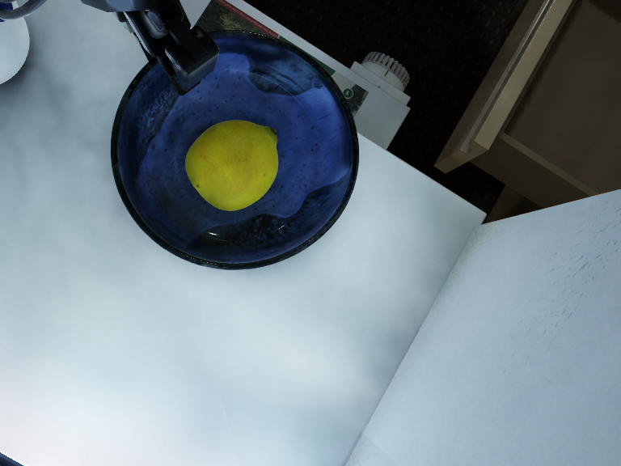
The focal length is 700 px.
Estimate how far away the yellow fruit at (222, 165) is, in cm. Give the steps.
Real size ≈ 7.0 cm
Endpoints: (185, 165), (277, 165)
Size in the image = 277 - 185 = 92 px
Depth = focal length × real size / size in the image = 700 × 7.0 / 92 = 53.3 cm
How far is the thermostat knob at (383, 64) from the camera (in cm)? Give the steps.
Real size ≈ 5.9 cm
Endpoints: (367, 54), (409, 80)
Size in the image = √((409 - 367)² + (80 - 54)²) = 49 px
Depth = focal length × real size / size in the image = 700 × 5.9 / 49 = 84.3 cm
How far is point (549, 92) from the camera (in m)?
0.875
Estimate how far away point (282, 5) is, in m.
1.400
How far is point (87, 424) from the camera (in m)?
0.555
